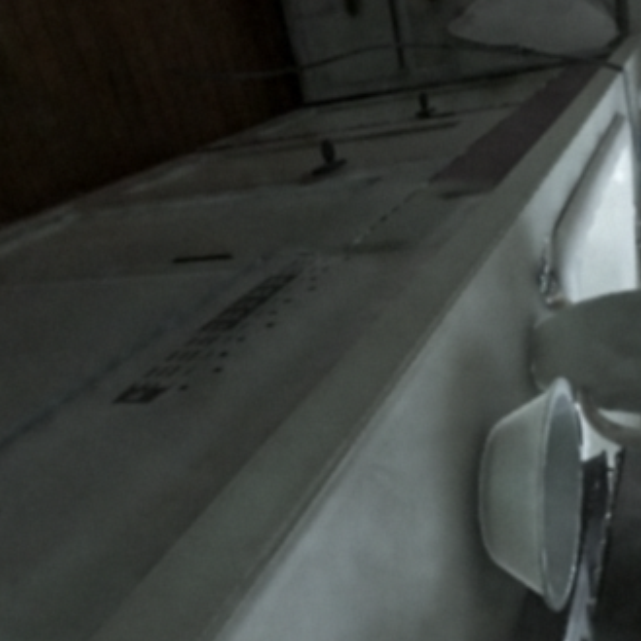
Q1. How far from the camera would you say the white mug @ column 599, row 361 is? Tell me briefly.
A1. 0.508 meters or so.

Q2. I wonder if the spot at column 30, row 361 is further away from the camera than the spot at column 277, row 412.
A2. yes

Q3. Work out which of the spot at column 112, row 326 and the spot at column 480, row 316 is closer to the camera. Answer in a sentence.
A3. The spot at column 480, row 316 is in front.

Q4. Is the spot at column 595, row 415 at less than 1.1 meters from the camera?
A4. yes

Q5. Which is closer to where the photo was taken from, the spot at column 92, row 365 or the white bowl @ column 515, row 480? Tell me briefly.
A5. The white bowl @ column 515, row 480.

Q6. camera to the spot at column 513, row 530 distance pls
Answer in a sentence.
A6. The spot at column 513, row 530 sits about 0.387 meters away.

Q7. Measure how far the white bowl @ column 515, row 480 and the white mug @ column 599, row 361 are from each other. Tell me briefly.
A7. Just about 0.161 meters.

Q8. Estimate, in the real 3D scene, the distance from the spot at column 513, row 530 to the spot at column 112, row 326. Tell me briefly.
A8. Around 0.304 meters, point to point.

